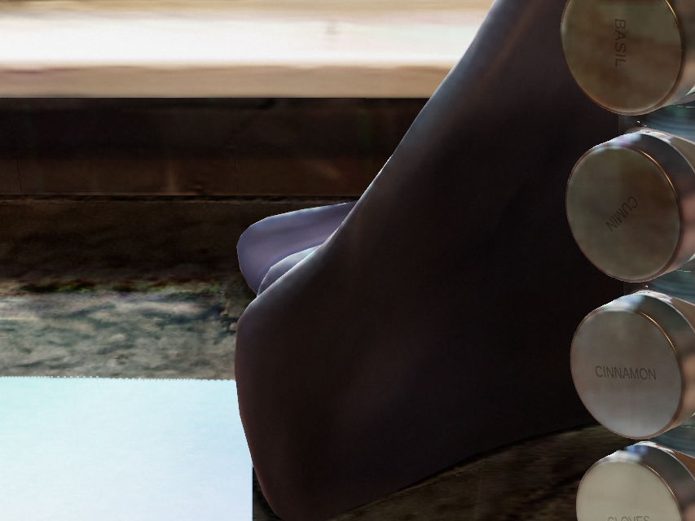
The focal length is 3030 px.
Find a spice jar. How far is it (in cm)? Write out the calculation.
Position in the image: (636, 387)
Edges: (624, 296), (686, 420)
Span in pixels = sqrt((686 - 624)^2 + (420 - 296)^2) = 139 px
True span: about 4.4 cm
Depth = focal length * true span / span in pixels = 3030 * 4.4 / 139 = 95.9 cm
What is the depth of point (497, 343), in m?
1.124
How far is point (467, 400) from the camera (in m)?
1.128
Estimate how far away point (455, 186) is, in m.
1.103
